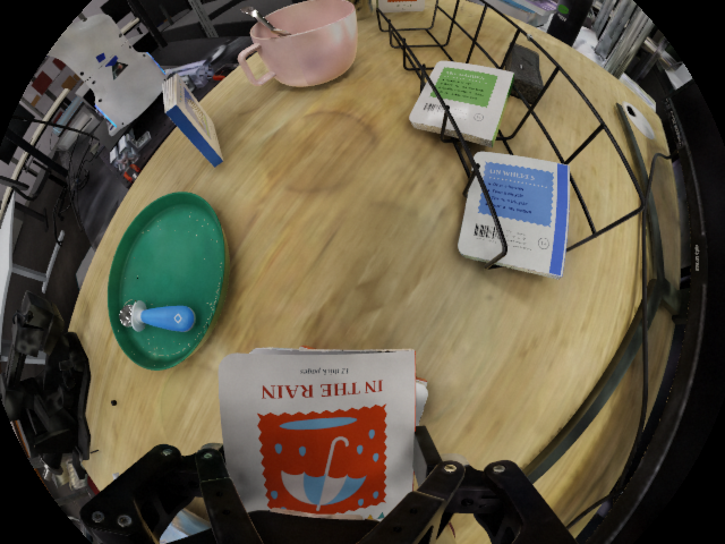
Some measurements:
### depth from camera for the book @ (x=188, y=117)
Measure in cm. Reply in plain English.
The book @ (x=188, y=117) sits about 18.5 centimetres away.

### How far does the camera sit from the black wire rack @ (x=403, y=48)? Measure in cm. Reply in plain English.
Estimated at 23.2 centimetres.

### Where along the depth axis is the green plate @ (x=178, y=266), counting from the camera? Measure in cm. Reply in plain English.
Approximately 22.4 centimetres.

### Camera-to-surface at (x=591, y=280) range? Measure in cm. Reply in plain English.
I'd say 19.3 centimetres.

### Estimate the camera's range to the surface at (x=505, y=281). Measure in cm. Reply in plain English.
Close to 20.2 centimetres.

